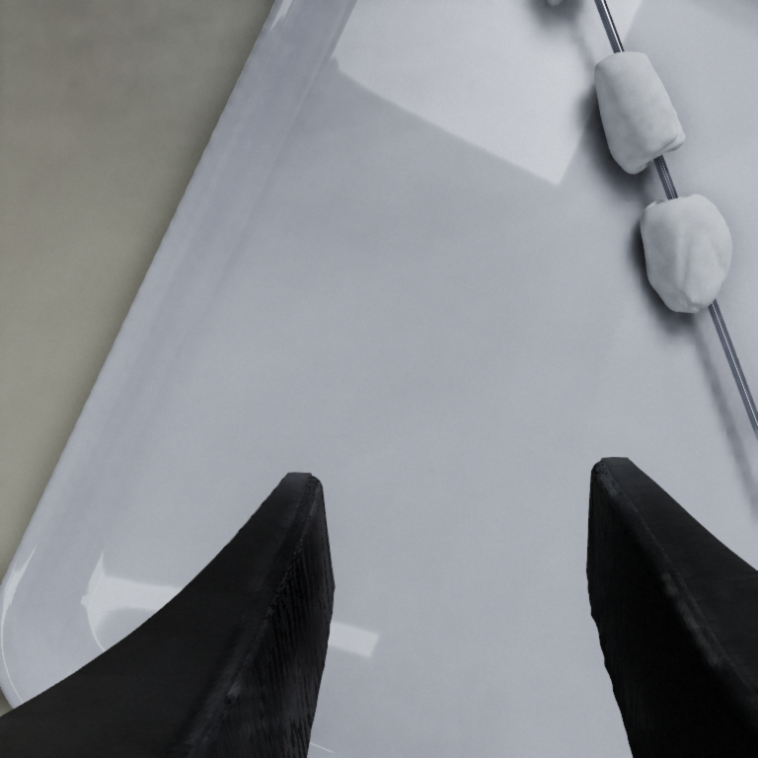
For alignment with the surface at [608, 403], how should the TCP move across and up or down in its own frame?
right 44 mm, then down 27 mm
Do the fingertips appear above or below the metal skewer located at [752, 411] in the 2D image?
below
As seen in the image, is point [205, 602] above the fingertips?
no
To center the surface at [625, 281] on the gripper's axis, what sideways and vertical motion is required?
right 48 mm, then up 1 mm
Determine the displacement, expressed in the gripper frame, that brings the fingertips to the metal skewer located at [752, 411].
right 81 mm, then down 27 mm, then forward 86 mm
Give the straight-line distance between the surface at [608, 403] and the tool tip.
103 mm
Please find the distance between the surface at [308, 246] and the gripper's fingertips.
104 mm
